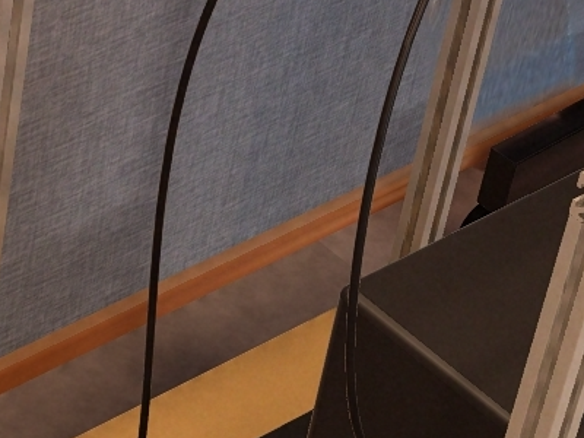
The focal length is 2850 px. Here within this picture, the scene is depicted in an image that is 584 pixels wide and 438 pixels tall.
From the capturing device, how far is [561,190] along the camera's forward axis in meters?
1.319

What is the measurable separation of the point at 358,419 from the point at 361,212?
101 mm

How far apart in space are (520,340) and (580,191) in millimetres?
117

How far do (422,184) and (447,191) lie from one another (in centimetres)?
1.5

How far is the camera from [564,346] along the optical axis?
108.5 centimetres

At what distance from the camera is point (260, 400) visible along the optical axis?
1.619m

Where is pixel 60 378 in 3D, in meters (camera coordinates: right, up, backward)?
(-0.148, -0.103, -1.828)

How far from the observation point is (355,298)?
3.783ft

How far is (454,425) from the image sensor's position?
1.213 m

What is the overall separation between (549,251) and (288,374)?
1.262 feet

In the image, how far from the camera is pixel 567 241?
41.88 inches

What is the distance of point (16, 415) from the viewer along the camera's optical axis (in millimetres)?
1796

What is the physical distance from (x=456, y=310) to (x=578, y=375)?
14.0cm

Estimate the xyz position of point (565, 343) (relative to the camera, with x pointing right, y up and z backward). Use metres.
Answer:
(0.104, -0.047, -1.084)

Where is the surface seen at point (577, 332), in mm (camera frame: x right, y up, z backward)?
(108, -43, -1077)

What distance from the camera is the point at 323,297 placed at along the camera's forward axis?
193.0 cm

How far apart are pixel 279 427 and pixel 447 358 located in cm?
35.3

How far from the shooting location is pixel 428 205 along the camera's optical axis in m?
1.665
